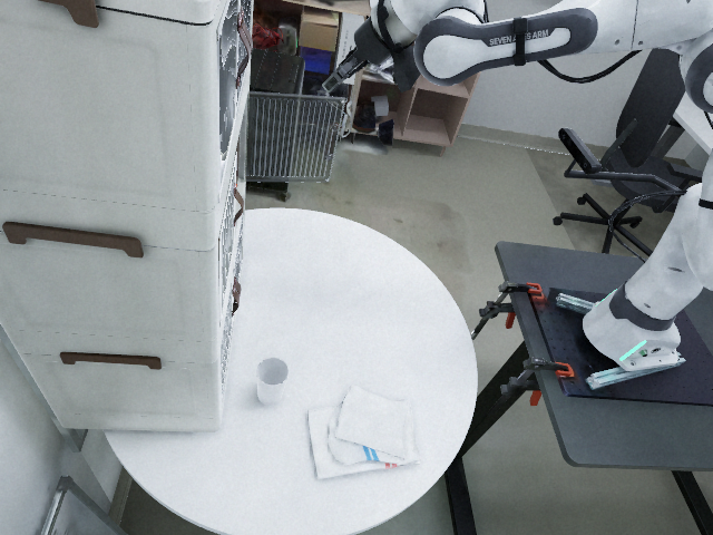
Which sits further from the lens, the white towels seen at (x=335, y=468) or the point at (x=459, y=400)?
I think the point at (x=459, y=400).
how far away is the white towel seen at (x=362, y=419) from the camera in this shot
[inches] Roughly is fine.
Roughly 39 inches from the viewpoint.
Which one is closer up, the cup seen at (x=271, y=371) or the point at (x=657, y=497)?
Looks like the cup seen at (x=271, y=371).
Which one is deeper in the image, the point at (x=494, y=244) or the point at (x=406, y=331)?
The point at (x=494, y=244) is deeper.
